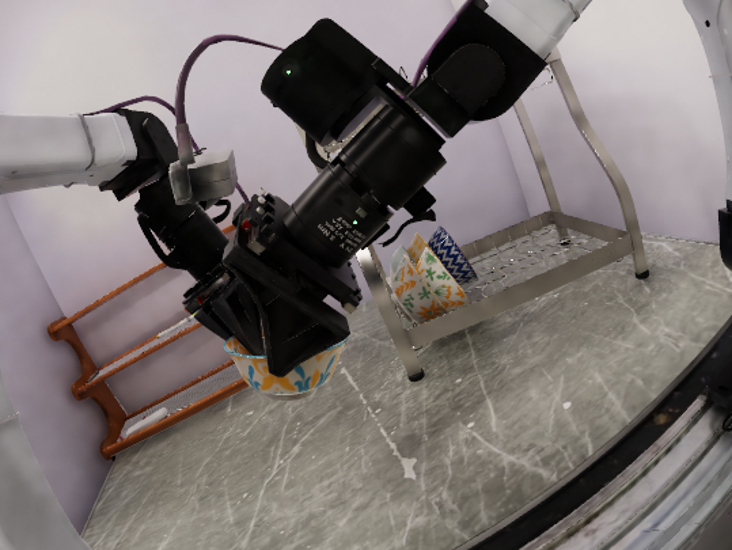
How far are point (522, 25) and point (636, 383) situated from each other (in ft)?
1.151

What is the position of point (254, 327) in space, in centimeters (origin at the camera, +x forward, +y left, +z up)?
(41.9, 11.8, -5.6)

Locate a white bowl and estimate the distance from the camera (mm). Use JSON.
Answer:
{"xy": [413, 288], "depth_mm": 550}

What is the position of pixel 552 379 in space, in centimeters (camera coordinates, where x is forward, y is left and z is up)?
(42.4, -21.4, -11.7)

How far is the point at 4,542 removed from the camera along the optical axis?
117 mm

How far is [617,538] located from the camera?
0.219 metres

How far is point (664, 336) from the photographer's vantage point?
38.7 centimetres

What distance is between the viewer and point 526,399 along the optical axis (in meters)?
0.413

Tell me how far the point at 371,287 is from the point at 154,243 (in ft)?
0.916

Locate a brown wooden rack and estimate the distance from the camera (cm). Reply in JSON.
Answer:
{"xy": [59, 330], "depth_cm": 68.7}

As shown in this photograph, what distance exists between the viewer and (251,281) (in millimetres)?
255

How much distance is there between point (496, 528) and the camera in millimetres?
282

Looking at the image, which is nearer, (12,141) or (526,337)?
(12,141)

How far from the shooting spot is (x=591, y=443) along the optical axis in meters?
0.312

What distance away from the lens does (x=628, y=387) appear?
0.350 meters

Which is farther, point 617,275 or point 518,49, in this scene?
point 617,275

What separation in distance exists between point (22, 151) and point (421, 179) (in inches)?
11.20

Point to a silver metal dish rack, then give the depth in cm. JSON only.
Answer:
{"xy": [621, 246], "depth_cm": 50.6}

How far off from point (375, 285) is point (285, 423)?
252mm

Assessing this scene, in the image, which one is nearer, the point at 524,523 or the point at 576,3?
the point at 576,3
